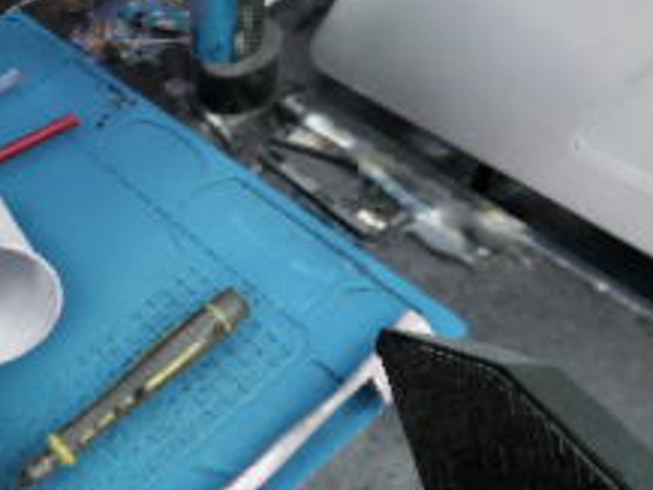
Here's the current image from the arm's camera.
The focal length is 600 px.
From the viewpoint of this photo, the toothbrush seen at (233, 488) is 20 centimetres away.
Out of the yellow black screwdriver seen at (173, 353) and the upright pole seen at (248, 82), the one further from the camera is the upright pole.
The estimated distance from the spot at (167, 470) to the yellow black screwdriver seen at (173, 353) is 5 centimetres.
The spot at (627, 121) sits 27 centimetres from the camera.
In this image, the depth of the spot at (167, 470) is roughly 21 centimetres.
